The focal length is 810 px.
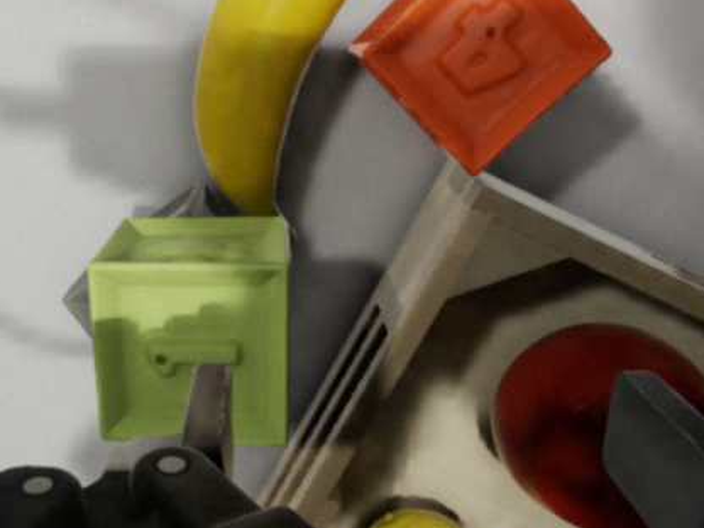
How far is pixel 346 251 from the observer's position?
323 millimetres

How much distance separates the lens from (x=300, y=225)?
0.32m

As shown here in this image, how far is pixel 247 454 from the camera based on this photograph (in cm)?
34.7

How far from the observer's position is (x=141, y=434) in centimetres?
22.0

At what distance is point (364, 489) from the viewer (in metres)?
0.35

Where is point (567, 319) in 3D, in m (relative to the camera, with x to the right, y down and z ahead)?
(0.082, 0.022, 0.332)

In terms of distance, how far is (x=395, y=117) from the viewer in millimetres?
309

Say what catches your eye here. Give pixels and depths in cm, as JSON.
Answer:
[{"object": "orange block", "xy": [467, 11], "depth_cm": 25.0}]

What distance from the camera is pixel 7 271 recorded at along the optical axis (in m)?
0.31

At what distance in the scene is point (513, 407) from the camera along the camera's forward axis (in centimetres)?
30.0
